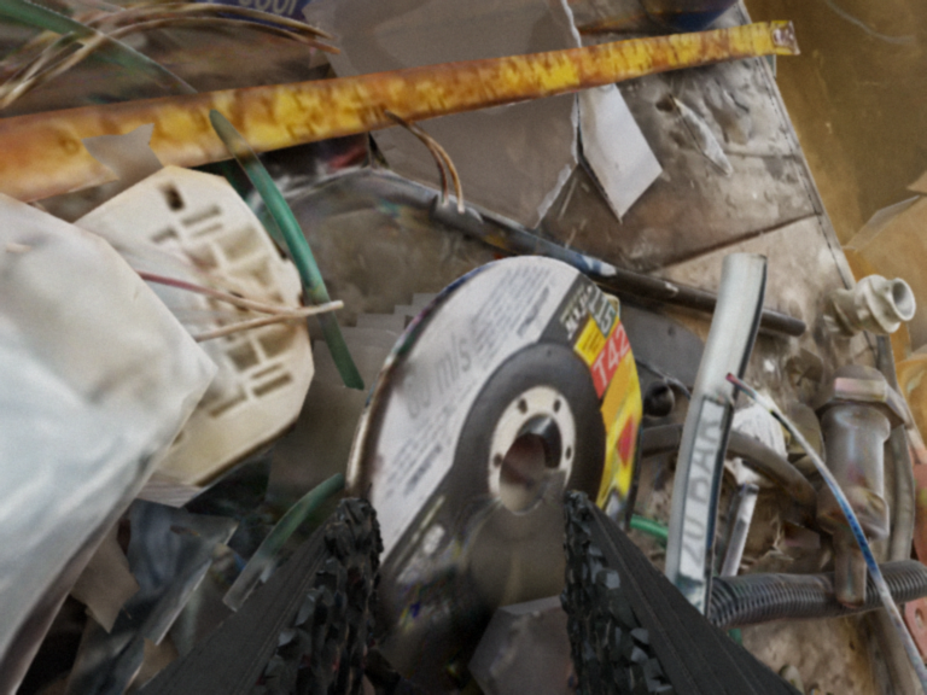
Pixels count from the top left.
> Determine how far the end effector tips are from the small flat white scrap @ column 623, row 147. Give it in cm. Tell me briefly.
Roughly 21.7cm.
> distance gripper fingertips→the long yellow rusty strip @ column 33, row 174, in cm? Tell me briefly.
Around 11.8cm to the long yellow rusty strip @ column 33, row 174.
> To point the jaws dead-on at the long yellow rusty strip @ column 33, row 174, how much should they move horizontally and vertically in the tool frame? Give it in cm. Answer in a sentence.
To line the gripper up with the long yellow rusty strip @ column 33, row 174 in its own frame, it should move 9.4cm left and 4.3cm up.
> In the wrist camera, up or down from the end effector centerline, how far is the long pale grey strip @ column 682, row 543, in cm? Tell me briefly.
Approximately 5.9cm down.
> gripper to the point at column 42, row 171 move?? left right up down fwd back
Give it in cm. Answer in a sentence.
The fingertips need to go 9.3cm left, 4.3cm up and 6.0cm forward.
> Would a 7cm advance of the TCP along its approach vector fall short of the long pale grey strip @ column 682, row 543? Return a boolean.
false
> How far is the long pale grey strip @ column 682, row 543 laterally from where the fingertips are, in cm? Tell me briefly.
Around 6.1cm right.
